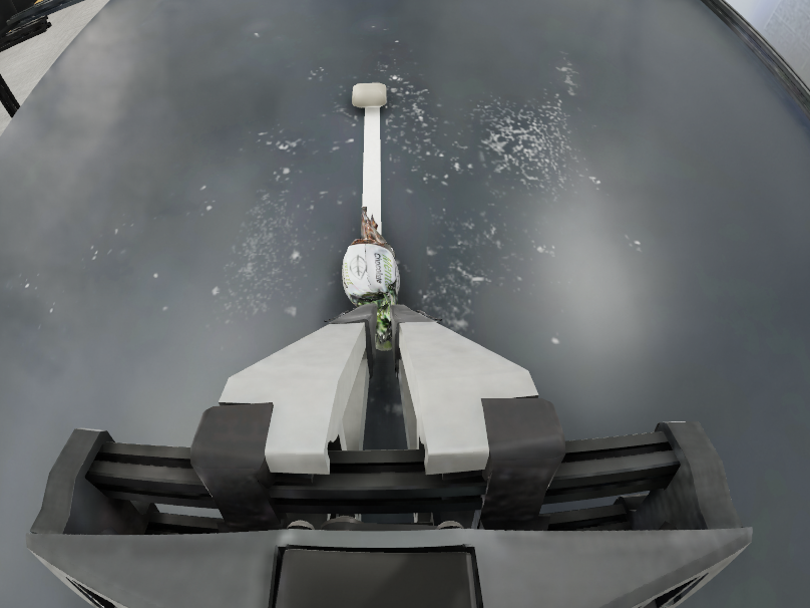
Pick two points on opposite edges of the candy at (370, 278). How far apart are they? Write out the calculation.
Physical span: about 2.2 cm
Edge pixels: (342, 278), (399, 278)
Apparent span = 399 - 342 = 57 px
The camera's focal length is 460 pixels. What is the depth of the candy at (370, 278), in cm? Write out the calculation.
Distance = focal length * physical span / apparent span = 460 * 2.2 / 57 = 17.8 cm
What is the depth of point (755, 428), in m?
0.160
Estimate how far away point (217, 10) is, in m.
0.320
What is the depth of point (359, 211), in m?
0.208
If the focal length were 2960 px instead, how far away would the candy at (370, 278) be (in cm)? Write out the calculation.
Distance = focal length * physical span / apparent span = 2960 * 2.2 / 57 = 114.2 cm
